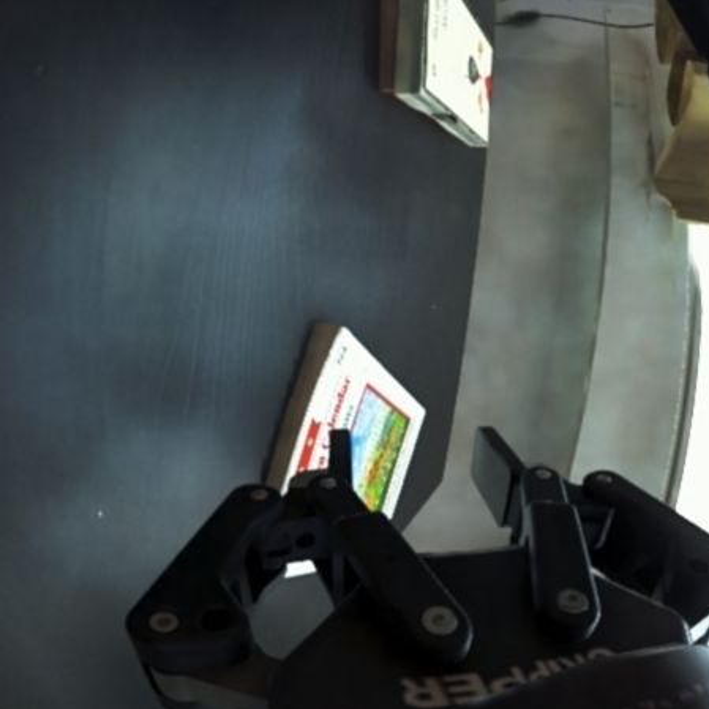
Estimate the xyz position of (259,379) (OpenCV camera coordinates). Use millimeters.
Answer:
(-41, 11, 195)

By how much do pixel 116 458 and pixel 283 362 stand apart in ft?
0.31

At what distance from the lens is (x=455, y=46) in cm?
25.9

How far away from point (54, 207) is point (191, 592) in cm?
9.9

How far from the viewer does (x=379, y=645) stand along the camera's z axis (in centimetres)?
6.8

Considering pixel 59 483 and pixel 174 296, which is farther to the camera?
pixel 174 296

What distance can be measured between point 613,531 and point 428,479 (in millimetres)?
403

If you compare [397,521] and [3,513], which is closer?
[3,513]

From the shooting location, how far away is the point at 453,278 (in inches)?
17.83

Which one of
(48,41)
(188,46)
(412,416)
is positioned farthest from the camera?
(412,416)

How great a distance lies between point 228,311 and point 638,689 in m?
0.17

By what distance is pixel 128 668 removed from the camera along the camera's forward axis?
0.448 feet

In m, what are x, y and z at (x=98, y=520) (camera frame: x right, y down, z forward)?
(-0.083, 0.052, 0.125)

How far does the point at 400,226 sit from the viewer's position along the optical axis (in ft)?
1.00

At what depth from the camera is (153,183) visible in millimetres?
126

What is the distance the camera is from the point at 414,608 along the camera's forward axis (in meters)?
0.07

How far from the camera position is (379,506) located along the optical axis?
33.6 cm
